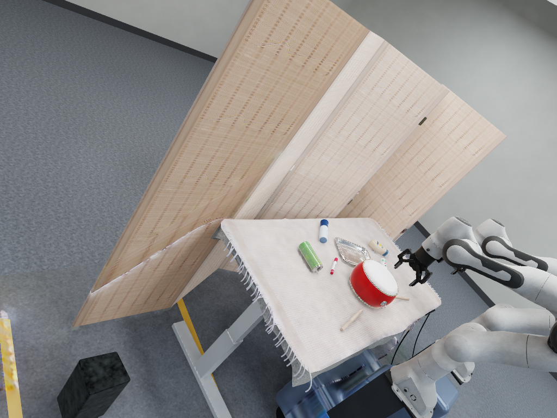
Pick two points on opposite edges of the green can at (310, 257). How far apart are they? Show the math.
Real span ≈ 15.3 cm
Edge pixels: (301, 242), (319, 270)
Span in pixels = √((319 − 301)² + (270 − 242)²) = 33 px
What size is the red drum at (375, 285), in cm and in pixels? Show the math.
Real span ≈ 23.2 cm
Edge pixels: (356, 265), (390, 302)
Span in pixels = √((390 − 356)² + (302 − 265)²) = 50 px
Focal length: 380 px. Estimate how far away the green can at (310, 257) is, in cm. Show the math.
Distance from the camera = focal length × real span ÷ span in pixels = 380 × 15.3 ÷ 33 = 176.2 cm
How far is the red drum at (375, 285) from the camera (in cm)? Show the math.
Distance from the camera = focal length × real span ÷ span in pixels = 380 × 23.2 ÷ 50 = 176.3 cm
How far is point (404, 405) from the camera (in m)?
1.451
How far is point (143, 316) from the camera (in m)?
1.942
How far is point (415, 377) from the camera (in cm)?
145.4
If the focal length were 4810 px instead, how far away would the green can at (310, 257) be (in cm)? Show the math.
Distance from the camera = focal length × real span ÷ span in pixels = 4810 × 15.3 ÷ 33 = 2230.1 cm
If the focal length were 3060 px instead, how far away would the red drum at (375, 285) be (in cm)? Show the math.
Distance from the camera = focal length × real span ÷ span in pixels = 3060 × 23.2 ÷ 50 = 1419.8 cm
